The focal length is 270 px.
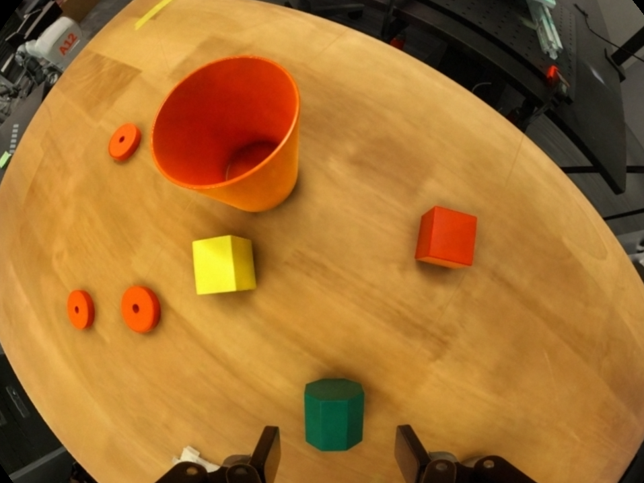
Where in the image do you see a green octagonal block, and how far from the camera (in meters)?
[326,413], 0.134 meters

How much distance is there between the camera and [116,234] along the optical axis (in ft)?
0.62

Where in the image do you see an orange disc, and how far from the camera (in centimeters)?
(133, 307), 17.2 centimeters

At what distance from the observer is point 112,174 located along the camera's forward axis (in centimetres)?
19.8

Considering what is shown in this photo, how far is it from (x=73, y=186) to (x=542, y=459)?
1.906 feet

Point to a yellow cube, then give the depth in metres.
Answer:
[233,262], 0.157 metres

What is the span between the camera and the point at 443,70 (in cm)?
34.3

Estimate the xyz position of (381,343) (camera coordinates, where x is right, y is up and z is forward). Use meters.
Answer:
(0.041, -0.070, 0.175)

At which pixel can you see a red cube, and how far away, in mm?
(445, 238), 156 mm

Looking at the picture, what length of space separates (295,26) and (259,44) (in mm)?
43

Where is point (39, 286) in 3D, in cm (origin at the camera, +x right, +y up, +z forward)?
(-32.5, -4.8, 18.5)

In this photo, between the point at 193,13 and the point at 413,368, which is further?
the point at 193,13

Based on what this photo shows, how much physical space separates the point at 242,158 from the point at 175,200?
0.06 meters

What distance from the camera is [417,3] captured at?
251mm

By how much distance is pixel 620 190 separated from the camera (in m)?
0.21

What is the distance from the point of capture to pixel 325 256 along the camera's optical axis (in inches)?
7.23

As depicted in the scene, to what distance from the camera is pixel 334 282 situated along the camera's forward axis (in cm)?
18.1

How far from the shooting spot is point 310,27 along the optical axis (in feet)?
0.70

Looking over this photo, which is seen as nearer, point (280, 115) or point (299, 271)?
point (280, 115)

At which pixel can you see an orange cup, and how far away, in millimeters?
(222, 119), 156 millimeters

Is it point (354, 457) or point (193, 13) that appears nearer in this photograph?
point (354, 457)

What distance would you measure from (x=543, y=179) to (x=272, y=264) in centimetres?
25.2
